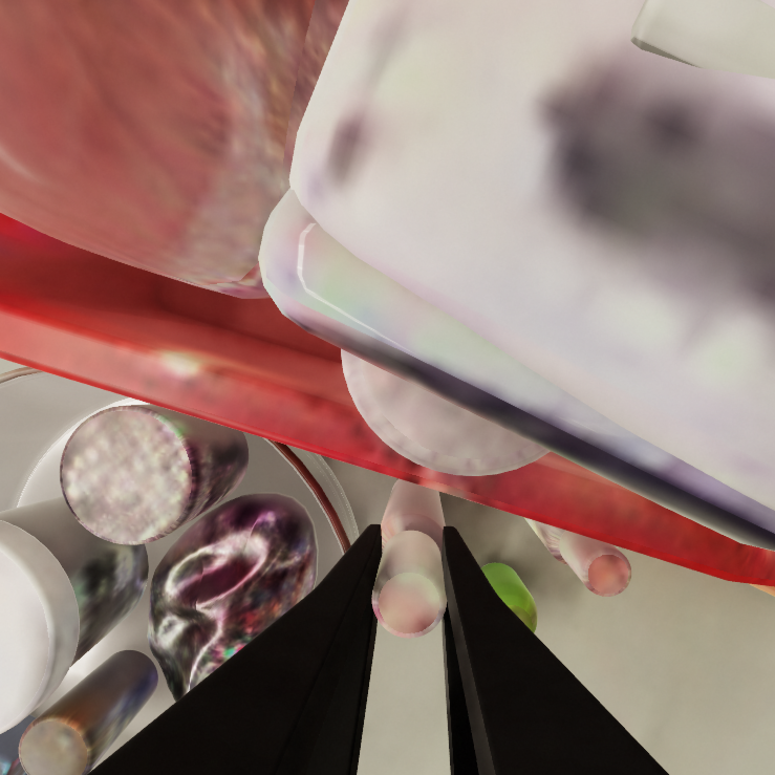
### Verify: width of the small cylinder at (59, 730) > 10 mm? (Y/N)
Y.

